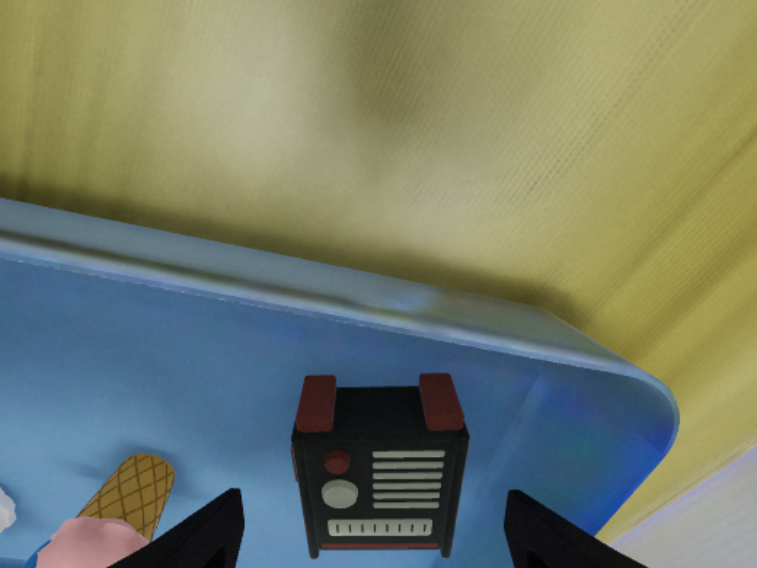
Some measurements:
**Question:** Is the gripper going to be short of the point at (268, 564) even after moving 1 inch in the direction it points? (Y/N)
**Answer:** Y

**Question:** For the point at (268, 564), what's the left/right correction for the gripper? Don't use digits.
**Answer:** left: two inches

